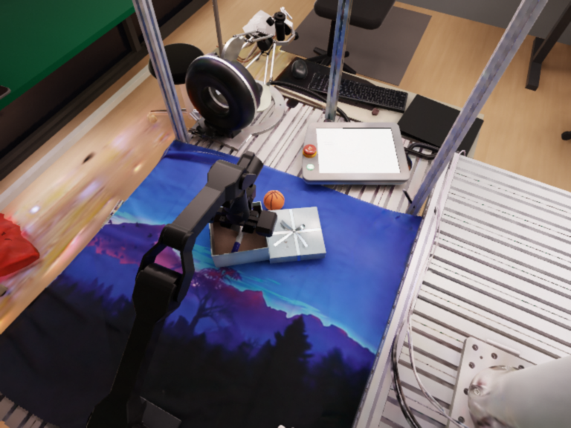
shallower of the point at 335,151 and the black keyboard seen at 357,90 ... the point at 335,151
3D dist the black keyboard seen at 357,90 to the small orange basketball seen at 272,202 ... 61.1 centimetres
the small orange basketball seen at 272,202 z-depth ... 101.3 centimetres
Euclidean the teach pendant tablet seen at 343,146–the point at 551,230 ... 61.1 centimetres
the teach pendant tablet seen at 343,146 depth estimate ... 114.2 centimetres
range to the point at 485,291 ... 86.5 centimetres
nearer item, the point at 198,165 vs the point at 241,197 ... the point at 241,197
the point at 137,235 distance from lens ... 100.4 centimetres
